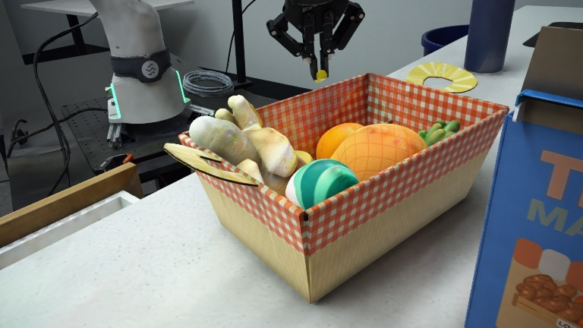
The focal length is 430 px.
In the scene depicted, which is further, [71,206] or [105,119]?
[105,119]

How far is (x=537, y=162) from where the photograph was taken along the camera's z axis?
22.8 centimetres

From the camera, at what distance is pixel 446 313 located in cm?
31.4

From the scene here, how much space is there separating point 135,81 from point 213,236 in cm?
58.8

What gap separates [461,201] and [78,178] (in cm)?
67.9

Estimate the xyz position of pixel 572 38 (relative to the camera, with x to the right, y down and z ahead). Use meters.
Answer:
(0.125, -0.056, 0.190)

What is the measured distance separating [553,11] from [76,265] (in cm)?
155.3

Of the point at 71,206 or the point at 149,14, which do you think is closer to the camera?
the point at 71,206

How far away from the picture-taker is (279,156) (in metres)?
0.37

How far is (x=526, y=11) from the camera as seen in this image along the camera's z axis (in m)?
1.39

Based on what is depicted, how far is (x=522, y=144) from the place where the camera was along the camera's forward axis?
23.1 centimetres

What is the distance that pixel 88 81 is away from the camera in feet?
4.59

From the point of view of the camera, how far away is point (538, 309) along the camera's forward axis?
255 mm

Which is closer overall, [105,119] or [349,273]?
[349,273]

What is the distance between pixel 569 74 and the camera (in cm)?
19.8

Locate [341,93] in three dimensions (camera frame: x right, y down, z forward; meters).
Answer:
(0.058, -0.083, 0.501)

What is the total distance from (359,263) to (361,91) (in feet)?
0.80

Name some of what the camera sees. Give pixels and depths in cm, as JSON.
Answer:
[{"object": "basket", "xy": [312, 250], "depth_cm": 29.0}, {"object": "blue water bottle", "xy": [480, 53], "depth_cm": 81.2}]
